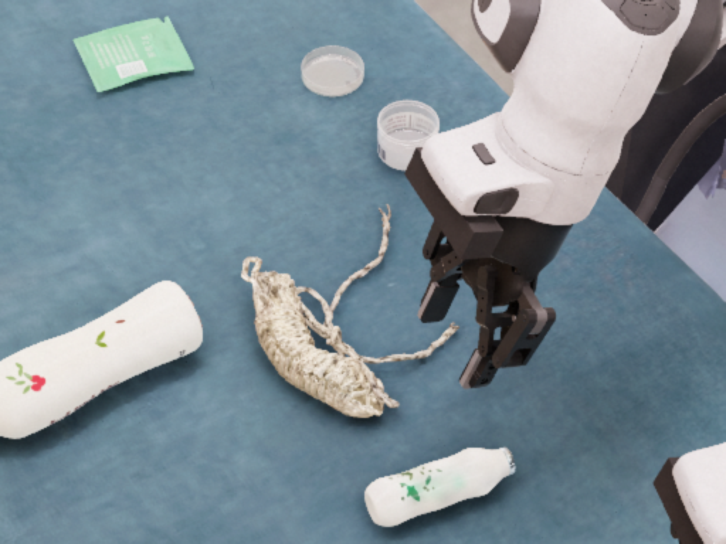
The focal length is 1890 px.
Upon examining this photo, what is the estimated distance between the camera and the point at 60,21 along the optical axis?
1858 mm

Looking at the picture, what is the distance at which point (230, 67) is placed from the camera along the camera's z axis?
5.956 ft

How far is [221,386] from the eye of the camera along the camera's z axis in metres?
1.556

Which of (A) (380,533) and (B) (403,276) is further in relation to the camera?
(B) (403,276)

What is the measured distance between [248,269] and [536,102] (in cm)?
44.4

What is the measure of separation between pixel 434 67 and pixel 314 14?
0.140 meters

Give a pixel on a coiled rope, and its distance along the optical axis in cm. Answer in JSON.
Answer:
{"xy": [275, 301], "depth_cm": 157.0}

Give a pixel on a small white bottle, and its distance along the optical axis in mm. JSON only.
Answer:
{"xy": [488, 468], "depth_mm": 1461}

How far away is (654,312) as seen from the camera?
5.289ft

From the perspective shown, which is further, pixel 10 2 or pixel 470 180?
pixel 10 2

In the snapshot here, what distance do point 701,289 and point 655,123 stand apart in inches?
12.26

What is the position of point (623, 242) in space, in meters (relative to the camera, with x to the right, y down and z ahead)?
(0.230, -0.026, 1.666)

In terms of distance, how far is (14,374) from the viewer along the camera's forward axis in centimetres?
148.1

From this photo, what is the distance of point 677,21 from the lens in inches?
48.84

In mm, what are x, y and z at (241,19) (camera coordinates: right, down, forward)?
(-120, -250, 1863)

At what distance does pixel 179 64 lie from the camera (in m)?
1.809

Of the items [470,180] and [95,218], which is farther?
[95,218]

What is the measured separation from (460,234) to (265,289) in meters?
0.319

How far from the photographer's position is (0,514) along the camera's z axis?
1.470 m
